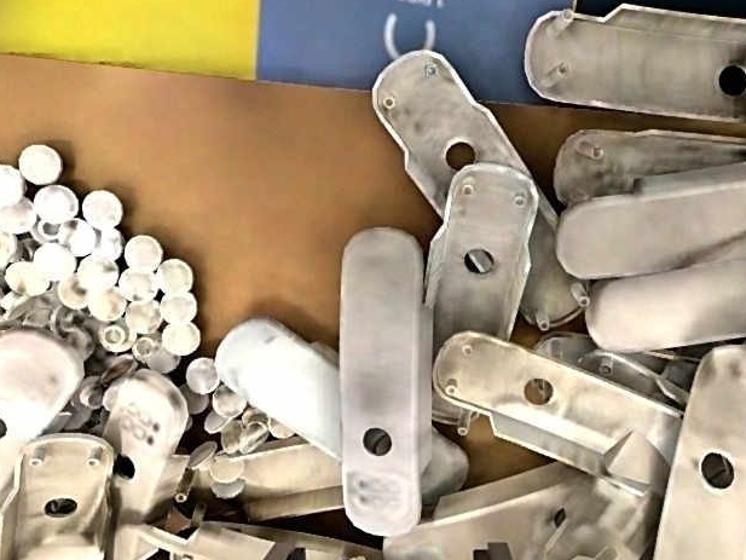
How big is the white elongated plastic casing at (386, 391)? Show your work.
Physical span ≈ 9.3 cm
Opposite edges: (386, 227), (386, 535)
Apparent span = 535 − 227 = 308 px
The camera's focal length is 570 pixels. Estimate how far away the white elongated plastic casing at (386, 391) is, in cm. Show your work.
Distance from the camera = focal length × physical span / apparent span = 570 × 9.3 / 308 = 17.2 cm
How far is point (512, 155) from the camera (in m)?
0.16
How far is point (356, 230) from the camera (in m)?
0.17
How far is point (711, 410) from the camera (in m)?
0.15
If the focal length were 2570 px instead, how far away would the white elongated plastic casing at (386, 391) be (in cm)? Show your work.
Distance from the camera = focal length × physical span / apparent span = 2570 × 9.3 / 308 = 77.6 cm
